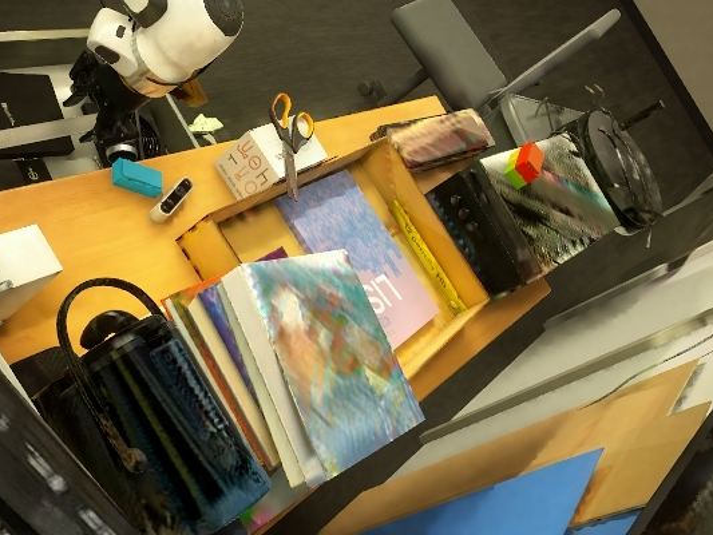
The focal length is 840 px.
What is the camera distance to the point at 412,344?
1.405 meters

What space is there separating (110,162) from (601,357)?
63.41 inches

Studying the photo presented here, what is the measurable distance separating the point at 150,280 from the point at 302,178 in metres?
0.339

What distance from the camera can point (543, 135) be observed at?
9.622 ft

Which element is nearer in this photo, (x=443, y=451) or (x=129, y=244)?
(x=129, y=244)

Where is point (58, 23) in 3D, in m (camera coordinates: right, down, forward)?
(-0.886, -0.726, 2.519)

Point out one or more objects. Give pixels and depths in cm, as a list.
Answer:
- book (276, 304): 87.1 cm
- white box (15, 264): 81.5 cm

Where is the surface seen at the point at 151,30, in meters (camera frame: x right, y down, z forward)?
(-0.259, -0.300, 1.070)

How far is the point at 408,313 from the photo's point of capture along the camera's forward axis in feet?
4.597

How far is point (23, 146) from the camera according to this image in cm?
118.8

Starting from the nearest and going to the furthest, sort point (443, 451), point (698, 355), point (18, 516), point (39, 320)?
point (18, 516) < point (39, 320) < point (698, 355) < point (443, 451)

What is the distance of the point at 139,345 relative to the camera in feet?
2.465

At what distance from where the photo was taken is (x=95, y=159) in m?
1.301

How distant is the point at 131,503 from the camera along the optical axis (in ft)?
2.546

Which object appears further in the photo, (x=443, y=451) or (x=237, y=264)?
(x=443, y=451)

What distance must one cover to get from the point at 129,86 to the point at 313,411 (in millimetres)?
548

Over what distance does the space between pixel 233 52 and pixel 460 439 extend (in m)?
1.589

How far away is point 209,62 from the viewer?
109.4 centimetres
